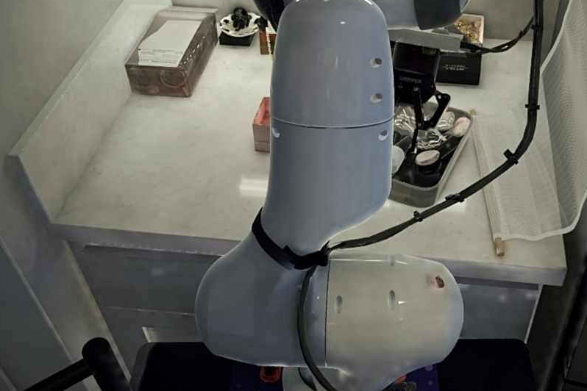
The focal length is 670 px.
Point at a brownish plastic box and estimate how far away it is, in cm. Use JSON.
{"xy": [164, 87], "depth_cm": 132.1}
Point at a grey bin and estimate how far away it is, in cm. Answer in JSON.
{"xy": [421, 195], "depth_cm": 109.8}
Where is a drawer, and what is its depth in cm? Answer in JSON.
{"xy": [146, 285], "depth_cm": 120.0}
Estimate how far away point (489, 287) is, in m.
1.104
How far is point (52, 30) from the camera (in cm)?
108.9
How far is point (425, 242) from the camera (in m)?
1.064
